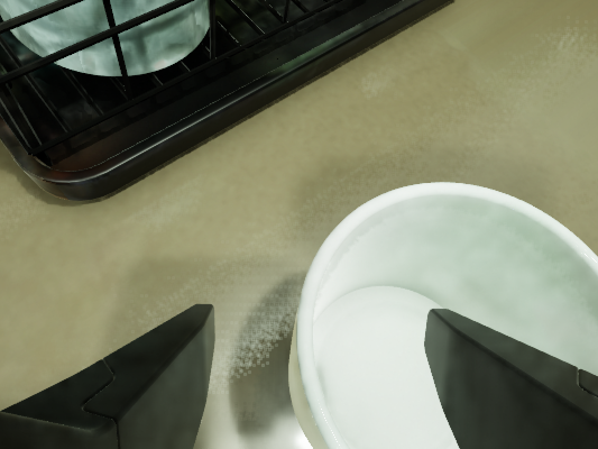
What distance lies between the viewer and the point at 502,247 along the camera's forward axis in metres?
0.150

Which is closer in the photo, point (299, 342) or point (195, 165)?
point (299, 342)

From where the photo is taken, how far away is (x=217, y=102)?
0.655 ft

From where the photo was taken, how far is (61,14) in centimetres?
16.9

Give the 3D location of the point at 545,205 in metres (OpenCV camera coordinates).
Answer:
(0.115, -0.009, 0.228)

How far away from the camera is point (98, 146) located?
0.199 meters

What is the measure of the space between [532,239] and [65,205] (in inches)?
6.76

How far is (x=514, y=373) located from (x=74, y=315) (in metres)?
0.153

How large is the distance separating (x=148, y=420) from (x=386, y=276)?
5.03 inches

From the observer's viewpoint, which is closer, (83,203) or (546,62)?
(83,203)

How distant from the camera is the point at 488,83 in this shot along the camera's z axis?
0.257 meters

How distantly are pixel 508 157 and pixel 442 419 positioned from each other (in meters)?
0.131

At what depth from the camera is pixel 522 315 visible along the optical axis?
15.9 cm

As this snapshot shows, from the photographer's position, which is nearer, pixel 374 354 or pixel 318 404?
pixel 318 404

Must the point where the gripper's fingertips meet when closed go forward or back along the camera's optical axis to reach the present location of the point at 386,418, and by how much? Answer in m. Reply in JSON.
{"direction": "forward", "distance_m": 0.060}

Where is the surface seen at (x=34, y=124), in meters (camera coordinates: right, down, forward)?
(-0.114, -0.043, 0.199)

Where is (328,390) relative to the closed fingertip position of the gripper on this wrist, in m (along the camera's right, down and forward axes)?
(0.006, 0.035, 0.061)

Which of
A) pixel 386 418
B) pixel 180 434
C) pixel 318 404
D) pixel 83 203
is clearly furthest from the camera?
pixel 83 203

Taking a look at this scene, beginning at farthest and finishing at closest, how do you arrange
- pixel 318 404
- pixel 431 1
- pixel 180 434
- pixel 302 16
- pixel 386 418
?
pixel 431 1
pixel 302 16
pixel 386 418
pixel 318 404
pixel 180 434

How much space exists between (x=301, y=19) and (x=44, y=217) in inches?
5.78

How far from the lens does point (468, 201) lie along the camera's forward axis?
138mm

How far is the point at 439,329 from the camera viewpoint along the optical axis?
10.0cm

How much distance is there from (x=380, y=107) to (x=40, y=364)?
18.6cm

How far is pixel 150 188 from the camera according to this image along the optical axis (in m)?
0.201

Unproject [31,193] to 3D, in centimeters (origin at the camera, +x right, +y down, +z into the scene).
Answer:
(-11.0, -1.3, 19.1)

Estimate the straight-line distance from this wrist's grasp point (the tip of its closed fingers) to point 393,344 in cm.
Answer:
8.1

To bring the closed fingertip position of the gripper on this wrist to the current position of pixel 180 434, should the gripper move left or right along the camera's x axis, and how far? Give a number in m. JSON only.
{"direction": "left", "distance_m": 0.025}
